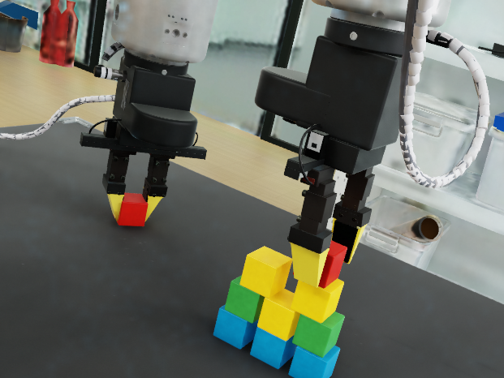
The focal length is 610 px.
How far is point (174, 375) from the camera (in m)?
0.489
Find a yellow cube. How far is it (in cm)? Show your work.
Pixel: (274, 272)
Endpoints: (256, 292), (275, 251)
Apparent span = sqrt((275 - 256)^2 + (292 - 251)^2) = 45 px
Actual span ≈ 4.1 cm
Distance from the camera = focal length * actual span / apparent span = 610 * 4.1 / 45 = 55.6 cm
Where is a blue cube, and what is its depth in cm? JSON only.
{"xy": [302, 369], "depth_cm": 52.1}
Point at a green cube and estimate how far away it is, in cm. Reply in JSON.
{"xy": [316, 343], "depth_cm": 51.1}
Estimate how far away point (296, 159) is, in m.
0.421
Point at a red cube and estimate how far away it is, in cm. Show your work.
Pixel: (137, 215)
Endpoints: (120, 207), (146, 212)
Apparent span = sqrt((146 - 120)^2 + (212 - 207)^2) = 26 px
Actual span ≈ 3.1 cm
Distance from the camera = focal length * actual span / apparent span = 610 * 3.1 / 26 = 72.7 cm
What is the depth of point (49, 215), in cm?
68.8
